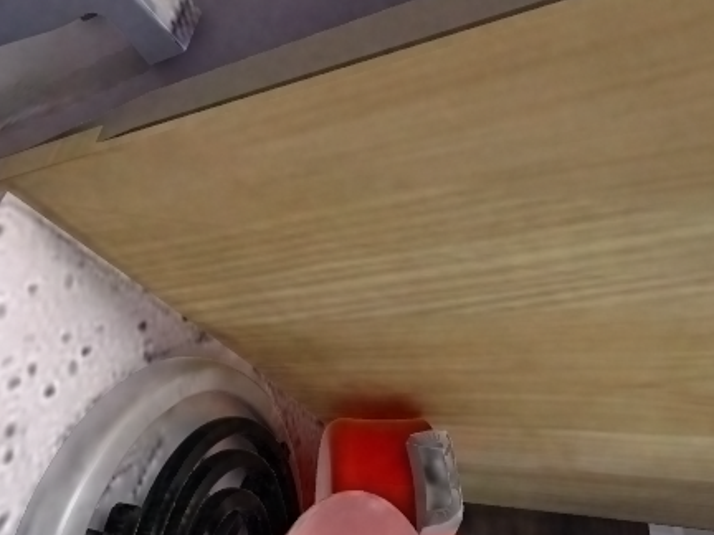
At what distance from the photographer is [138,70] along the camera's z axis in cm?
17.3

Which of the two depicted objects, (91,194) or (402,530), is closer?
(91,194)

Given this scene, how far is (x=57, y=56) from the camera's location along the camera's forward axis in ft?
0.700

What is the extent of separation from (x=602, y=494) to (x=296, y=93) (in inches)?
12.74

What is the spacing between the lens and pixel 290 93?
9.8 centimetres

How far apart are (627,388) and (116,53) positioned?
0.211 metres

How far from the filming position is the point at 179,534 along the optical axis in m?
0.159

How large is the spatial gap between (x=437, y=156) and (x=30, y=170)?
0.097 m

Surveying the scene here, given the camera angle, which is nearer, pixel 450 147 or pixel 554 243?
pixel 450 147

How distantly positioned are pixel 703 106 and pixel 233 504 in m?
0.166

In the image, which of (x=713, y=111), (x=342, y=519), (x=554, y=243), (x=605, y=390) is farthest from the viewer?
(x=605, y=390)

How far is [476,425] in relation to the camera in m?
0.254

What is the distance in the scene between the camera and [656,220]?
121 mm

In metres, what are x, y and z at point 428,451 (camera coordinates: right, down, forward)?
(0.024, 0.067, 0.216)

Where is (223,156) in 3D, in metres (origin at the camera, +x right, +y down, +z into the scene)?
(-0.029, -0.024, 0.114)

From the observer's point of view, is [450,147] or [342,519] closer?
[450,147]

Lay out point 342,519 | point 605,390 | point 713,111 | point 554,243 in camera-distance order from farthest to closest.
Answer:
1. point 605,390
2. point 342,519
3. point 554,243
4. point 713,111

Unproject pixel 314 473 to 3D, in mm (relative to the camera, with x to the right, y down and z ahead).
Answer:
(-23, 99, 275)

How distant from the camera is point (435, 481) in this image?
208 millimetres

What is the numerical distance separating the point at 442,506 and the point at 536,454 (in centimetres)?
9.3

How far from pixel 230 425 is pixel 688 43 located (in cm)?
16.0

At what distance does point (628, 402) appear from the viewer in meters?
0.209

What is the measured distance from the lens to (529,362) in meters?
0.192
